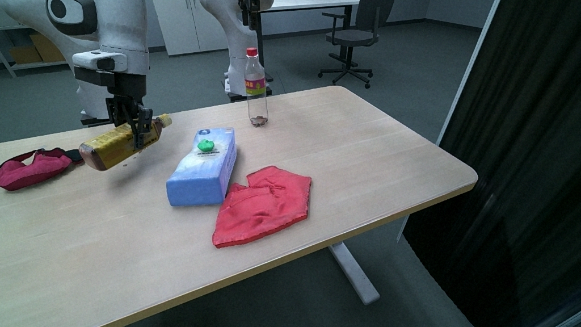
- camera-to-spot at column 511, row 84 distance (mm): 574
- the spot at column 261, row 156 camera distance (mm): 710
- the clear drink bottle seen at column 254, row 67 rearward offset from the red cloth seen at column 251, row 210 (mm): 214
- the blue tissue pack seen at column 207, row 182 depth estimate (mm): 526
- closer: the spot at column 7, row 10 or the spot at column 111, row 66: spot at column 111, row 66
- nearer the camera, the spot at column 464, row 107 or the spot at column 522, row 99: spot at column 522, row 99
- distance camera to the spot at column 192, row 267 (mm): 450
